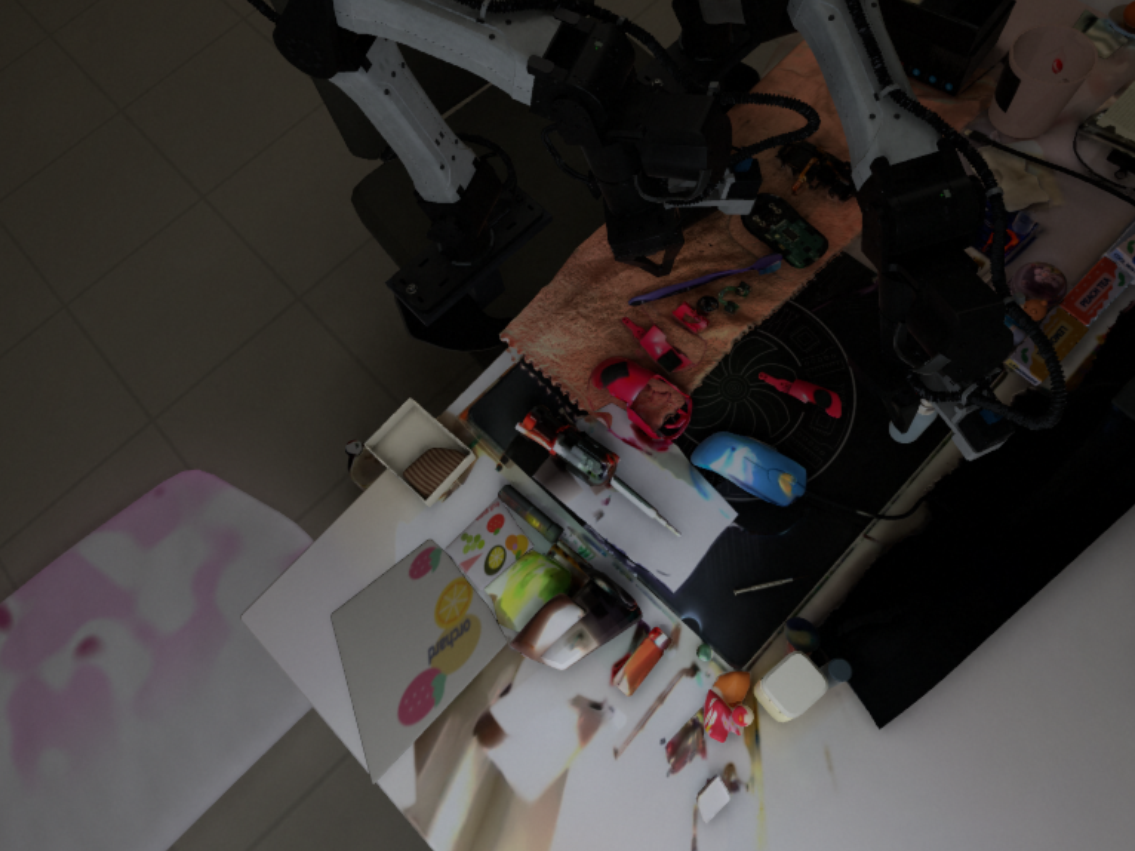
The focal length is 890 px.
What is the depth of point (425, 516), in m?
0.975
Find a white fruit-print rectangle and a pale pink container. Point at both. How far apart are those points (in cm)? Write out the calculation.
White fruit-print rectangle: at (396, 623), depth ≈ 92.9 cm
Pale pink container: at (1036, 91), depth ≈ 97.8 cm
Gap in the image plane ≈ 90.0 cm
Depth gap = 97.8 - 92.9 = 4.9 cm
Straight-line distance = sqrt(gap in the image plane^2 + depth gap^2) = sqrt(90.0^2 + 4.9^2) = 90.1 cm
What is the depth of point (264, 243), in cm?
203.4
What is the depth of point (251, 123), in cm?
219.4
